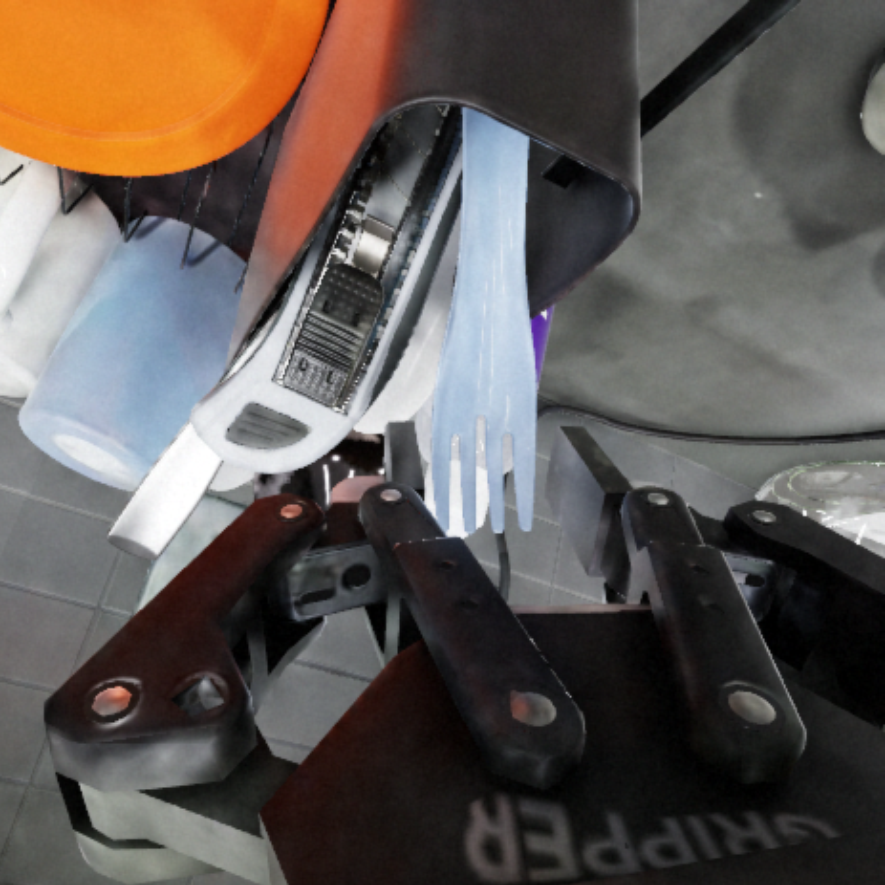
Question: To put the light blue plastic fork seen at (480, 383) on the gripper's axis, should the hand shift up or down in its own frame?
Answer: up

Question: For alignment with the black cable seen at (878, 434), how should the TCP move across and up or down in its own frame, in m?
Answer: 0.316 right, 0.102 down

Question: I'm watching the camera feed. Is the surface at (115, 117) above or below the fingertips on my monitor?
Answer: above

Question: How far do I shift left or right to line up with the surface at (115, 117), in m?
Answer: 0.114 left

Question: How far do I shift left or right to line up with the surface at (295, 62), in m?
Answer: 0.050 left

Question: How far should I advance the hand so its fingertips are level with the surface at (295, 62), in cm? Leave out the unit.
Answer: 9.7

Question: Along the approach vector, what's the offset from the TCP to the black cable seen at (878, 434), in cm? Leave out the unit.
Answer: 23.2

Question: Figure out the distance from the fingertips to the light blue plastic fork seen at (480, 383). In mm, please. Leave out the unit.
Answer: 19

